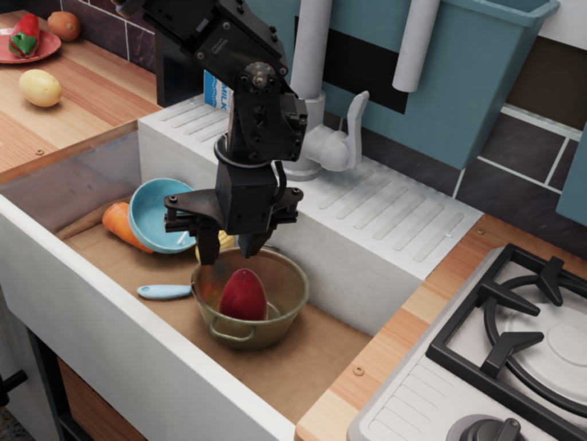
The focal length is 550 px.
the tap lever seen at (x=337, y=158) to the tap spout seen at (x=301, y=69) dist (cm)	7.6
the tap spout seen at (x=301, y=69) depth value (cm)	43.2
point (x=248, y=262) depth from viewpoint (cm)	47.7
Distance (the orange pear-shaped vegetable seen at (x=63, y=27), the yellow potato seen at (x=38, y=84)) (cm)	16.8
true distance point (x=207, y=224) to point (x=355, y=242) (cm)	11.9
distant one of the tap lever seen at (x=337, y=158), point (x=177, y=100)	point (x=177, y=100)
